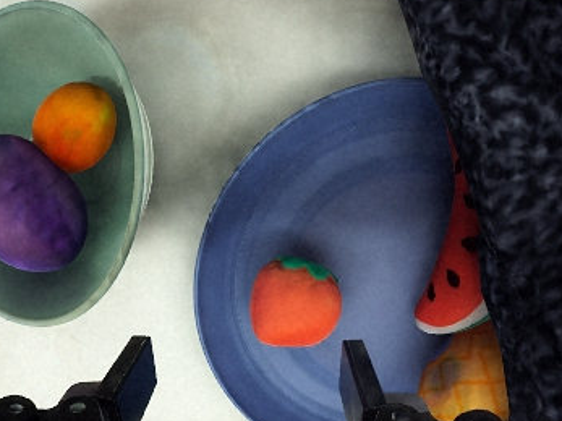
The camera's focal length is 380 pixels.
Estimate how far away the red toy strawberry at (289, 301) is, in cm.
19.8
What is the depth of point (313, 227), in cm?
22.4
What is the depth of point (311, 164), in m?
0.214
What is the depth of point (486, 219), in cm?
14.2
